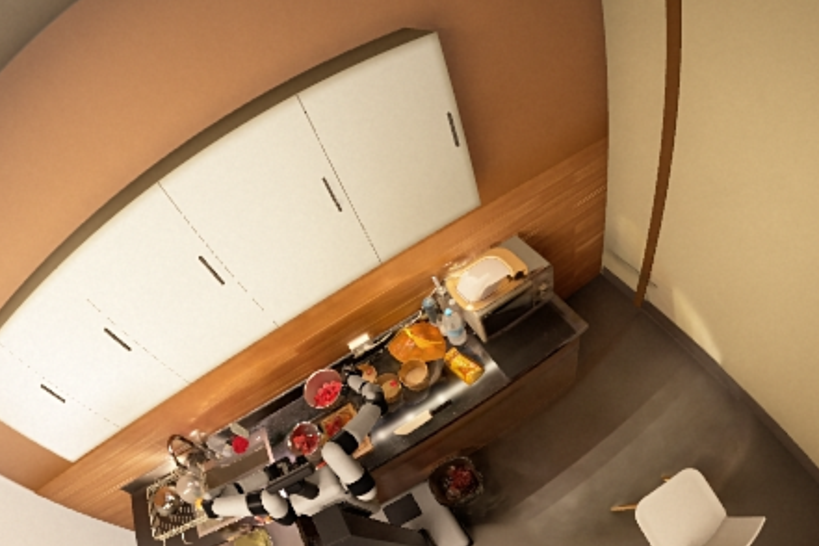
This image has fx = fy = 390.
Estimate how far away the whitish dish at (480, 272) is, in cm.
189.6
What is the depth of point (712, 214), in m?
1.574
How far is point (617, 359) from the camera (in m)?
2.378
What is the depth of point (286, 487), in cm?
100.8
